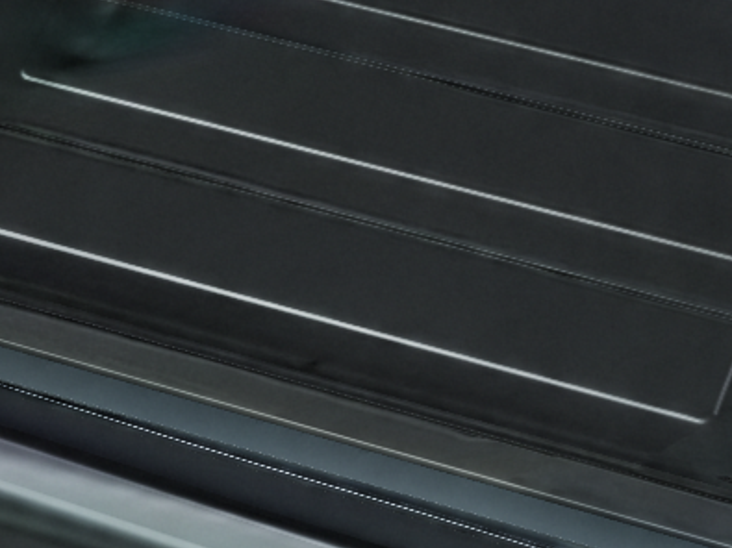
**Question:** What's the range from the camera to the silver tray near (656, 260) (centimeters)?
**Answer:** roughly 64.6cm

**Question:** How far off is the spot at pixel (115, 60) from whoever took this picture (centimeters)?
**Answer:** roughly 68.9cm

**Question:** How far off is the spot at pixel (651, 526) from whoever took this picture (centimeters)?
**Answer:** roughly 60.4cm

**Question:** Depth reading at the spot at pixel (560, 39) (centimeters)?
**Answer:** roughly 67.6cm

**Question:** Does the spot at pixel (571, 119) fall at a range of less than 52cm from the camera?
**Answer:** no

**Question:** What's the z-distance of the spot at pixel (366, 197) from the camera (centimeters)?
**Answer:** roughly 66.3cm

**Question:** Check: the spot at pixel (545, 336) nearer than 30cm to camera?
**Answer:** no

